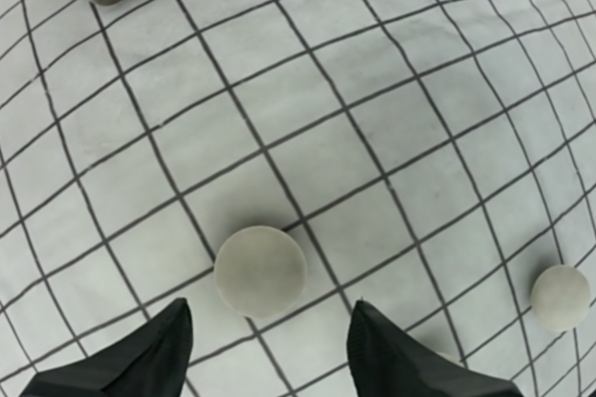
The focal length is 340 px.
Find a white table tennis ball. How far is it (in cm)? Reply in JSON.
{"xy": [257, 282], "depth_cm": 12.7}
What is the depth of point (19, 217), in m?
0.164
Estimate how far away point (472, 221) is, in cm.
16.8
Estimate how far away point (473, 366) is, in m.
0.173
